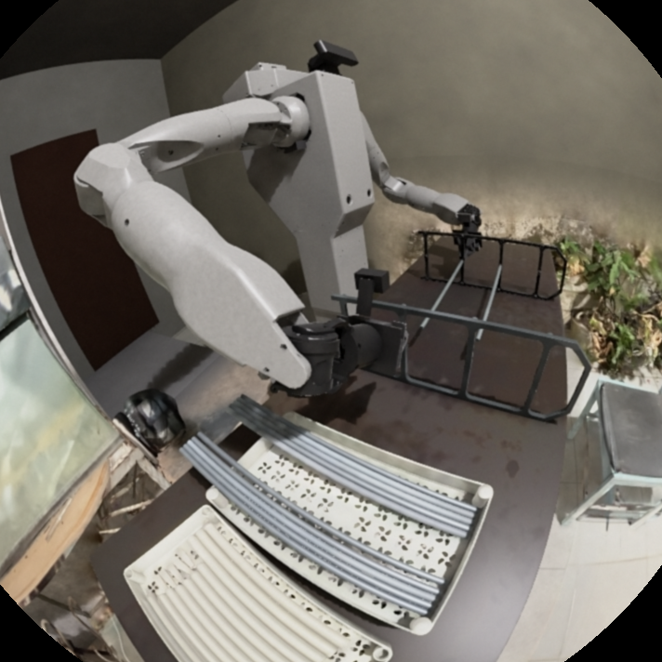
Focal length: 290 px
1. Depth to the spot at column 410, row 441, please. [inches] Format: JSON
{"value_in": 17.9}
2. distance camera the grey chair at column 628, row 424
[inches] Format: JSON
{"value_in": 22.6}
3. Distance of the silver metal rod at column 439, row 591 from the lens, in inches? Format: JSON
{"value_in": 7.5}
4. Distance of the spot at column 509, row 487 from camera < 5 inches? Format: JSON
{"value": false}
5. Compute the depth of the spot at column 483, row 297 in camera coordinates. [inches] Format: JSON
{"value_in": 31.5}
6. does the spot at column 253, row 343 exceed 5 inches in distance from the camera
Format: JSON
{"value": true}
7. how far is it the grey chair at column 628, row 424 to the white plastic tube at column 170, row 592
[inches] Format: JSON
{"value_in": 51.0}
